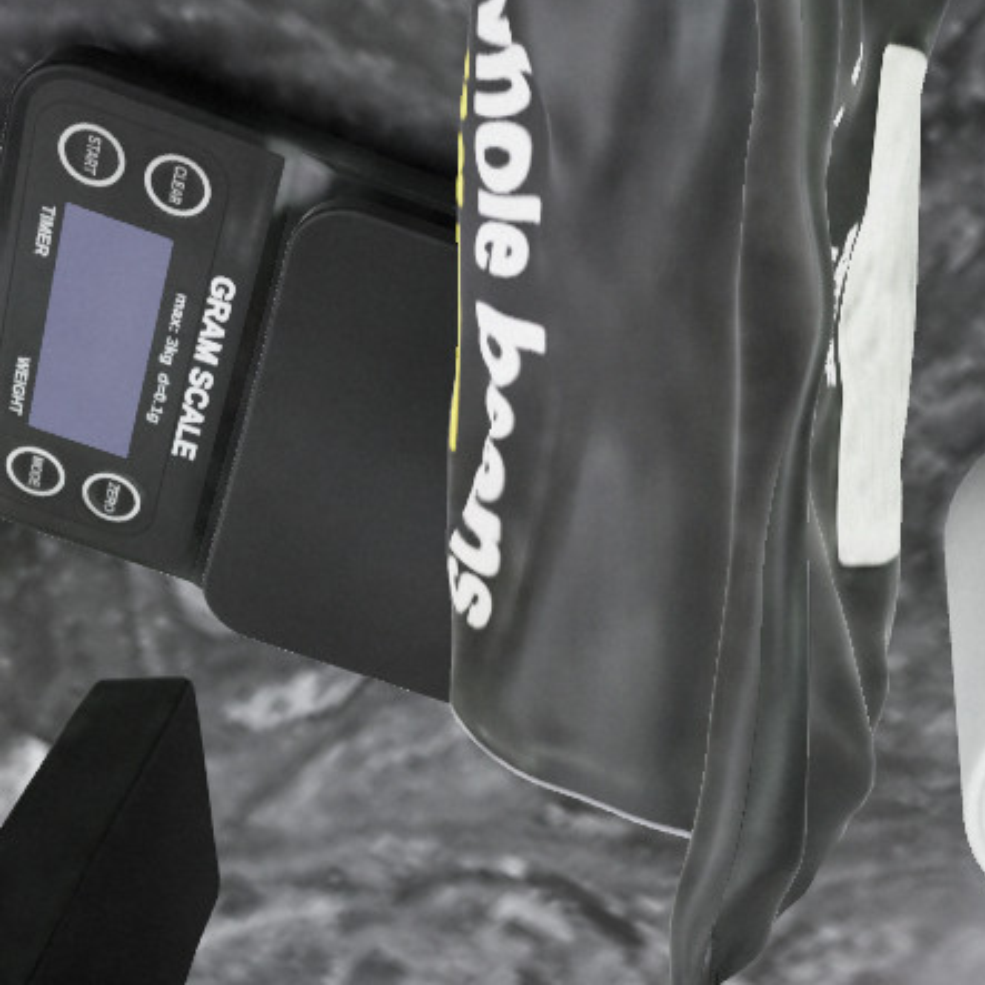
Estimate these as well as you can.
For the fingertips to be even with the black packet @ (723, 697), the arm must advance 1.8 cm.
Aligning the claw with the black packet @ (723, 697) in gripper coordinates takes 0.1 cm right and 1.1 cm down.
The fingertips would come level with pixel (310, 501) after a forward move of 22.9 cm.
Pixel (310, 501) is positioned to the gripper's left.
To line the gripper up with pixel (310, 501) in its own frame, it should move 9.4 cm left and 9.3 cm down.
